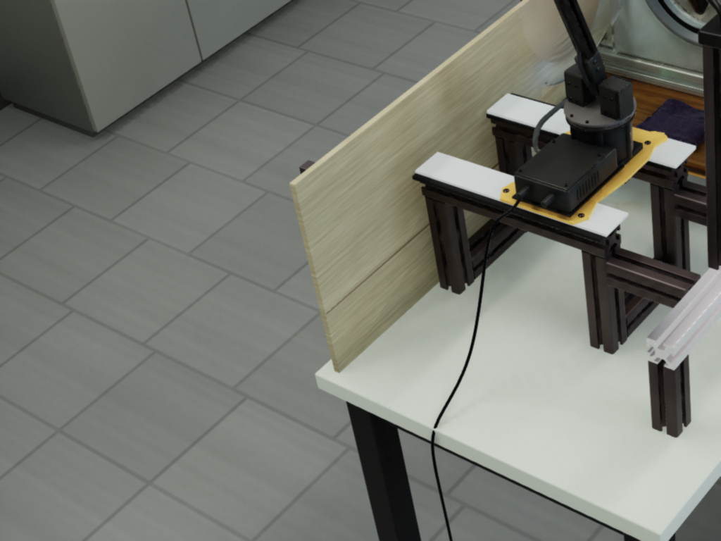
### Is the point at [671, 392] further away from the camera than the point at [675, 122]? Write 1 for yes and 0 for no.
0

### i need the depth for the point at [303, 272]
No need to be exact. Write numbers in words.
twelve feet

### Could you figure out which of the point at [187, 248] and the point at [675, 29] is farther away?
the point at [187, 248]

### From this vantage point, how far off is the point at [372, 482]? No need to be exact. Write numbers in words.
seven feet

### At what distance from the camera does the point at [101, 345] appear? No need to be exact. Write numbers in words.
eleven feet

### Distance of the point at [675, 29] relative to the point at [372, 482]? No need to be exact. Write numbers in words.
three feet

